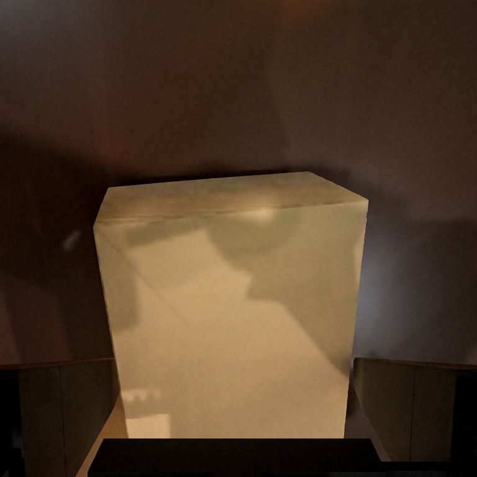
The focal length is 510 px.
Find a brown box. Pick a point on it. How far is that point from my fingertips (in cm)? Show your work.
Where the fingertips would meet: at (237, 367), depth ≈ 19.0 cm
Brown box: at (274, 330), depth ≈ 17.1 cm
Forward = object depth − fingertip depth = 17.1 − 19.0 = -1.9 cm
Right of the fingertips ≈ 1.2 cm
Down from the fingertips ≈ -1.8 cm
Straight-line distance = √(forward² + right² + down²) = √((-1.9)² + 1.2² + (-1.8)²) = 2.9 cm
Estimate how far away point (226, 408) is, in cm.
18.2
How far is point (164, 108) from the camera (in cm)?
18.0
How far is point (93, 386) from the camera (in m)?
0.16
